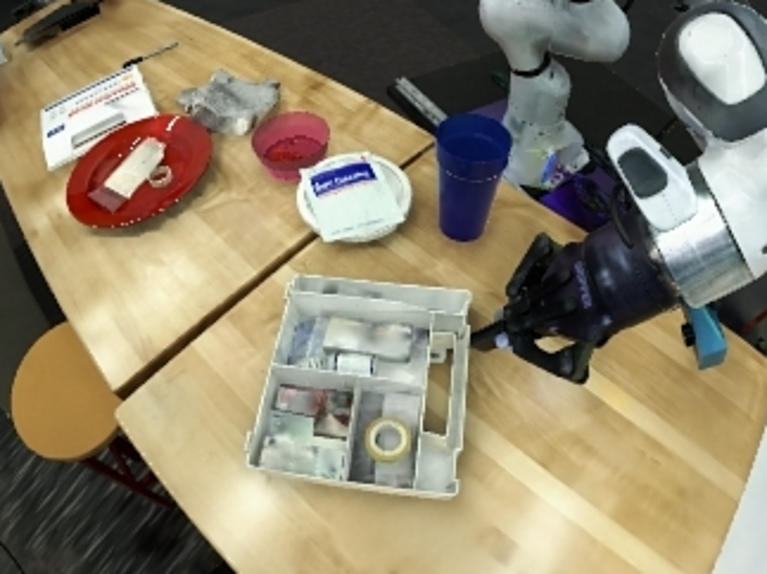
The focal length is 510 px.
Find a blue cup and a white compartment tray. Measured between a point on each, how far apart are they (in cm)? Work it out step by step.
Blue cup: at (459, 202), depth ≈ 58.2 cm
White compartment tray: at (328, 304), depth ≈ 56.0 cm
Difference across the image ≈ 19.0 cm
Depth difference = 58.2 − 56.0 = 2.2 cm
Straight-line distance = √(difference across the image² + depth difference²) = √(19.0² + 2.2²) = 19.1 cm
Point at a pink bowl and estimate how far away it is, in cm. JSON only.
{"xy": [317, 129], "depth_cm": 75.0}
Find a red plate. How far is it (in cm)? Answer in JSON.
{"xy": [93, 169], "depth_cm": 74.7}
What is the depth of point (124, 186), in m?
0.720
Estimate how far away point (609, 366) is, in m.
0.536
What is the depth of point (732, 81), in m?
0.230
